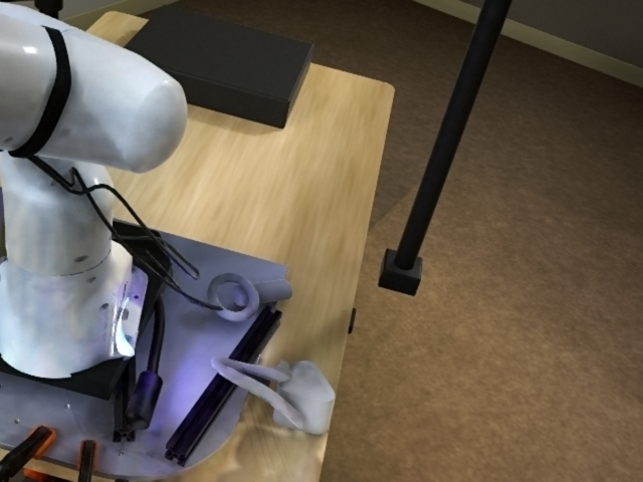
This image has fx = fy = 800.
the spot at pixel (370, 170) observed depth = 152.1 centimeters
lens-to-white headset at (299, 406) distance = 95.5 centimeters
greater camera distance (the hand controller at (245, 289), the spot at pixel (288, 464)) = the hand controller at (245, 289)
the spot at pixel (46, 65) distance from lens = 63.8 centimeters
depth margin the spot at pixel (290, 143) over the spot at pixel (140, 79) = 84.1 centimeters
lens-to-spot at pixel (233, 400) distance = 99.2 centimeters
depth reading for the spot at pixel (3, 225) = 107.9 centimeters
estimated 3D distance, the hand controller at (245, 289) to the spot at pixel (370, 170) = 50.2 centimeters
